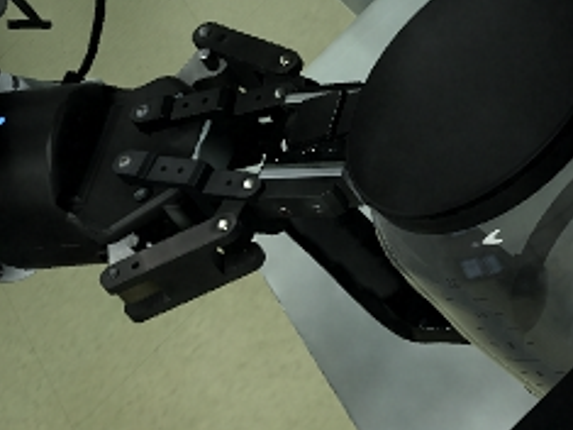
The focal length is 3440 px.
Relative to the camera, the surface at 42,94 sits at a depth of 1.40 m.
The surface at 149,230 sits 1.38 m from the camera.
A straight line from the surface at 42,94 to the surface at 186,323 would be 1.67 m long.
